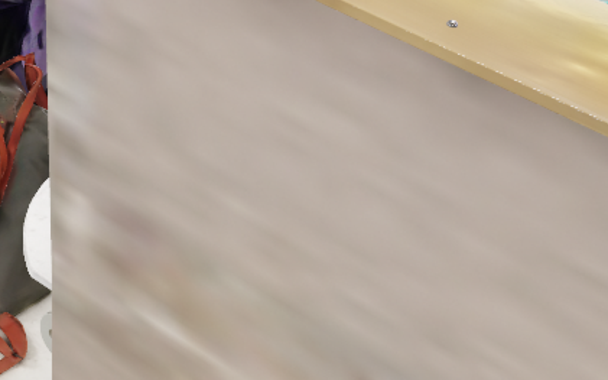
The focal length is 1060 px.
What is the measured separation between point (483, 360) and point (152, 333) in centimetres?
35.4

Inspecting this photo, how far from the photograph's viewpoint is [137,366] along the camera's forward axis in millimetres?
1018

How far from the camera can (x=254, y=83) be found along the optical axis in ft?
2.56

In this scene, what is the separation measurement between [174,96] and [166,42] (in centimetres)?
4.3

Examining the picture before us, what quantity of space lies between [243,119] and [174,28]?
0.09m

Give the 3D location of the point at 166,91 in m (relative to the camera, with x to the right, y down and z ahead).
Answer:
(-0.107, -0.077, 0.839)

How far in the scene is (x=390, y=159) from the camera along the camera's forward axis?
28.79 inches

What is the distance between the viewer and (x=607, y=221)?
25.51 inches

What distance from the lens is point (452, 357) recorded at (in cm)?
77.0

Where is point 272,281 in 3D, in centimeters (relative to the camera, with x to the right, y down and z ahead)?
(-2.6, 7.4, 85.4)

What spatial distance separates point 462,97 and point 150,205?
33.6 cm

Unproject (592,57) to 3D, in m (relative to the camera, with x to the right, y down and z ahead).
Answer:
(0.190, -0.087, 0.689)

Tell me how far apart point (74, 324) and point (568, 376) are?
53.3 cm

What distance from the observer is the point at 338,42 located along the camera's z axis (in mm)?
718

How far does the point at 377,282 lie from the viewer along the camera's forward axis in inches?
30.92

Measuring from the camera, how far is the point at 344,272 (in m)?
0.80

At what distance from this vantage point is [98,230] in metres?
0.97
